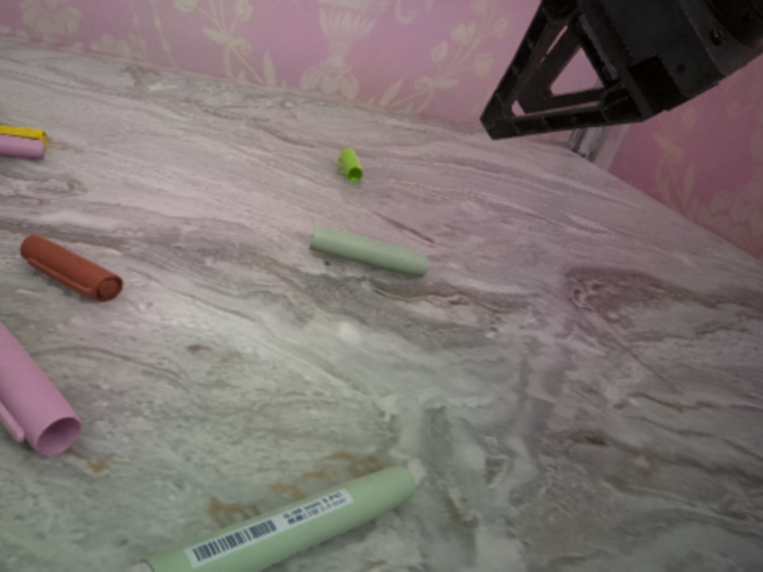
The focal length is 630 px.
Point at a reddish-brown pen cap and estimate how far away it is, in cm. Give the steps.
Location: (35, 253)
Opposite edges: (22, 244), (118, 294)
Apparent size = √((118 - 22)² + (294 - 244)²) = 108 px
Physical size ≈ 4.2 cm
Depth = focal length · physical size / apparent size = 630 · 4.2 / 108 = 24.5 cm
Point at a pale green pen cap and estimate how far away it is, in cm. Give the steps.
Location: (375, 248)
Opposite edges: (311, 236), (428, 267)
Apparent size = √((428 - 311)² + (267 - 236)²) = 121 px
Physical size ≈ 5.9 cm
Depth = focal length · physical size / apparent size = 630 · 5.9 / 121 = 30.7 cm
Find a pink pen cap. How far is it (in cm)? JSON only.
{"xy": [19, 385], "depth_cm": 17.0}
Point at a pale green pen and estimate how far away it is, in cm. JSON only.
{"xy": [364, 504], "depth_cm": 16.5}
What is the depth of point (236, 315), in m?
0.250
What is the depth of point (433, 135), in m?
0.615
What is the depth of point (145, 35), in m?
0.603
